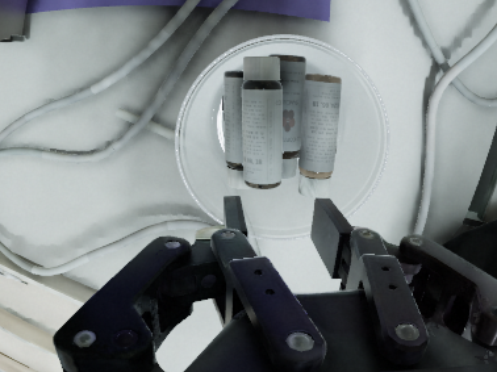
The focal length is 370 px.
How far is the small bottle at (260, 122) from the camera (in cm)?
20.8
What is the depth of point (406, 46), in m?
0.224
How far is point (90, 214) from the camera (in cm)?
31.1
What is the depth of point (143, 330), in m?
0.080
